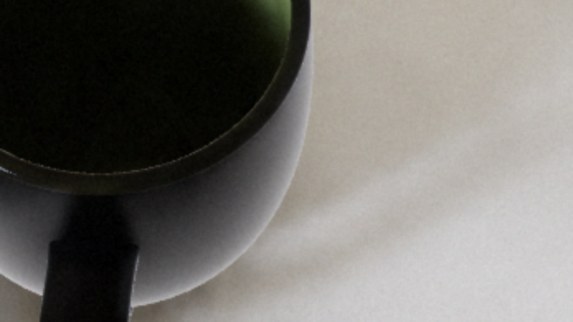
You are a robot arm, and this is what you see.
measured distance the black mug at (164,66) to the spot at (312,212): 7.0 cm.
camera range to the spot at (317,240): 26.8 cm.
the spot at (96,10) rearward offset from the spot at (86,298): 9.1 cm.
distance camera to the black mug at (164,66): 26.1 cm.
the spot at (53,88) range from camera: 25.2 cm.
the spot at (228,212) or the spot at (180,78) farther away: The spot at (180,78).
